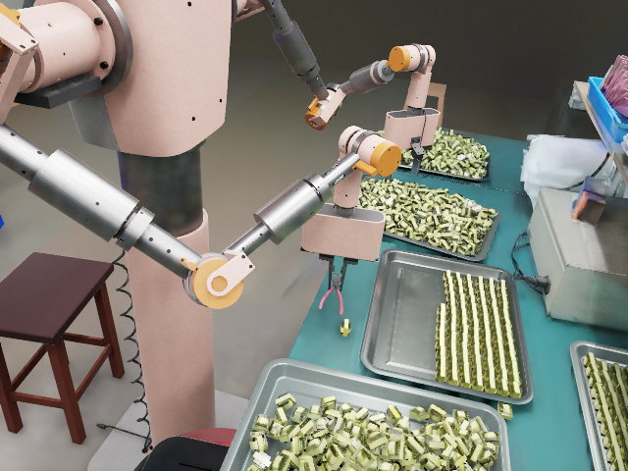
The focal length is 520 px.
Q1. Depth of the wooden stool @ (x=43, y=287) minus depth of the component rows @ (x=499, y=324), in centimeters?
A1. 43.9

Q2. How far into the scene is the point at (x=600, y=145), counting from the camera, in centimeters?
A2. 138.4

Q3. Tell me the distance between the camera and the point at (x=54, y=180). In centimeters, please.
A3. 61.8

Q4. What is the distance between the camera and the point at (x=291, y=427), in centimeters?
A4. 72.5

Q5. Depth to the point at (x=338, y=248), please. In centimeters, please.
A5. 95.0

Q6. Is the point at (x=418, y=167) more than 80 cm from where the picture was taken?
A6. Yes

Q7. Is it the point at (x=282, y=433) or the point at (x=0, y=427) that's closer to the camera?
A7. point at (x=282, y=433)

